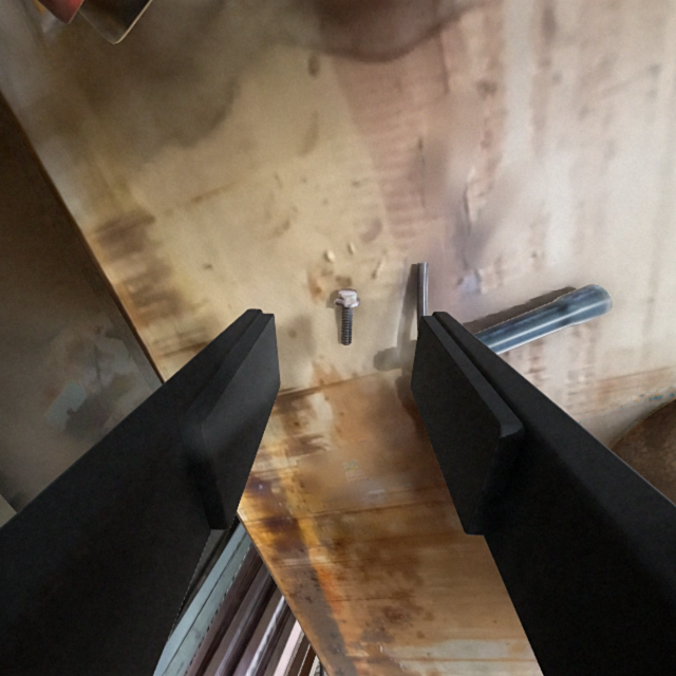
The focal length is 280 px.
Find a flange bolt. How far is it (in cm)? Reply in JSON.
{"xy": [346, 300], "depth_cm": 12.8}
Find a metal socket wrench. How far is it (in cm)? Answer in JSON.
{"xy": [586, 311], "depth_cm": 11.2}
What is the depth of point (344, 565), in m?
0.207
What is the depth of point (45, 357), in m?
1.409
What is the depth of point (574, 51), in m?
0.099
